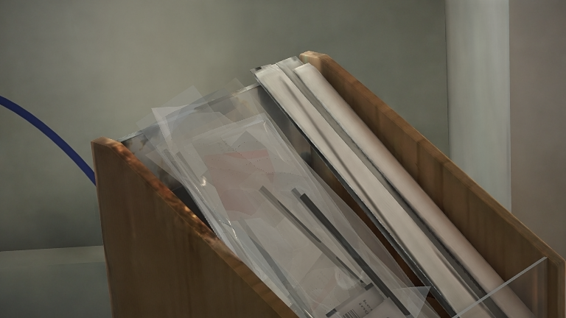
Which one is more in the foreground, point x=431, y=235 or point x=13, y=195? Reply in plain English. Point x=431, y=235, it seems.
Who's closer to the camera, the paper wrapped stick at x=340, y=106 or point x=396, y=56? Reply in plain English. Looks like the paper wrapped stick at x=340, y=106.
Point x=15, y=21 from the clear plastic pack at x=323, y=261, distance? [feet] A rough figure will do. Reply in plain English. That's roughly 2 feet.
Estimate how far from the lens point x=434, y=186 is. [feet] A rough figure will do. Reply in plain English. 3 feet from the camera.
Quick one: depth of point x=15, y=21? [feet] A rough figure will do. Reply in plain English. Estimated at 4 feet.
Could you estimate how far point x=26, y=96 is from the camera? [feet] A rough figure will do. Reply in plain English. I'd say 4 feet.
